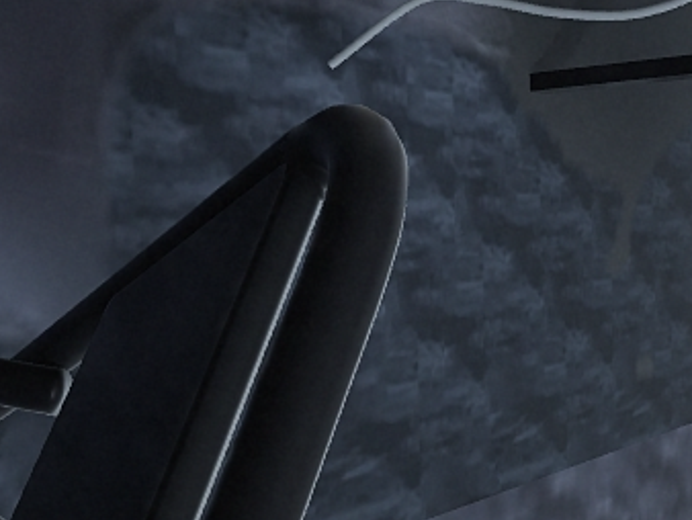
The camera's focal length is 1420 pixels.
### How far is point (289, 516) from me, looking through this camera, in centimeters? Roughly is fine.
25cm

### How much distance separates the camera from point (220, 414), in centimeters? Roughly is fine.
31cm

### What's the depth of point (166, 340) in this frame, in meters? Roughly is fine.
0.35m

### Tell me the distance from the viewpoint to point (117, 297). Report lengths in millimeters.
434mm

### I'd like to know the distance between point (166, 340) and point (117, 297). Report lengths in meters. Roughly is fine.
0.08m

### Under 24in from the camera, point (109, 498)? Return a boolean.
true

